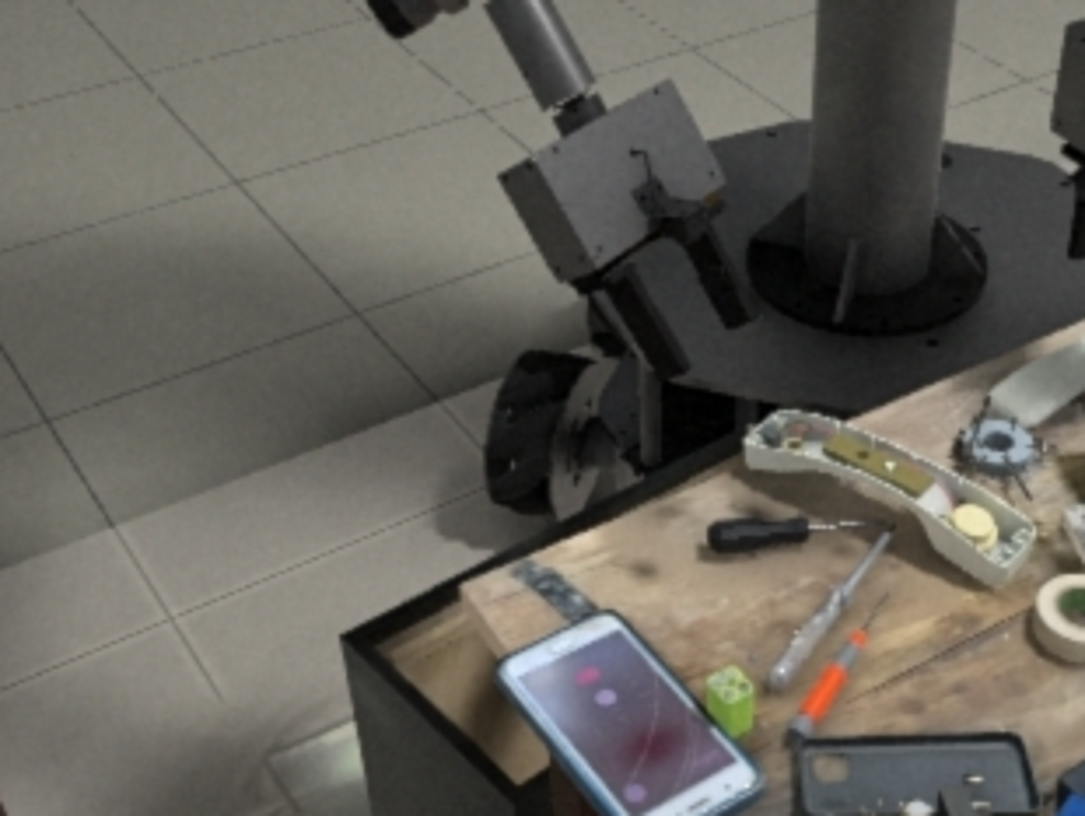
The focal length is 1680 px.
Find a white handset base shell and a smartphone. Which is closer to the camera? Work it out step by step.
White handset base shell: at (845, 453), depth: about 112.6 cm
Smartphone: at (645, 740), depth: about 96.1 cm
Comparison: 96.1 < 112.6
Closer to the camera: smartphone
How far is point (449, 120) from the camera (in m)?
2.611
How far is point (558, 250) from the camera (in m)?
1.096
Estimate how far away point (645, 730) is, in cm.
96.7
